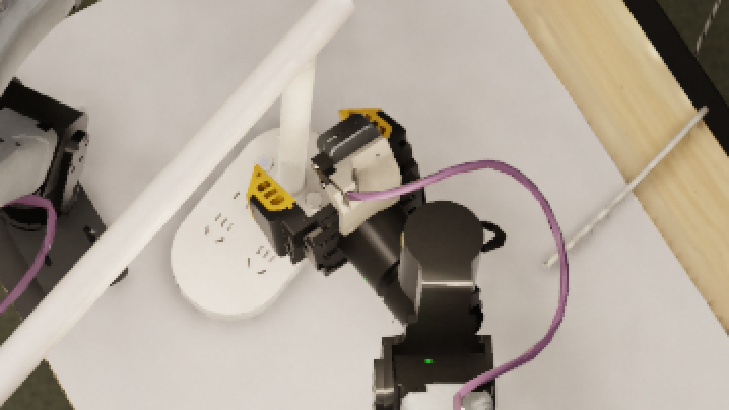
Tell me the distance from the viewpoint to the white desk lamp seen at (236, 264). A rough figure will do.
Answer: 5 ft.
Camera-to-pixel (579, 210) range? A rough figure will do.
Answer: It's 5 ft away.
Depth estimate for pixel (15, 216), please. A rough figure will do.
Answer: It's 5 ft away.
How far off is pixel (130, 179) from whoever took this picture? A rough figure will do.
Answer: Depth: 5 ft.
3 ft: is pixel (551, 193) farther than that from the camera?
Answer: yes
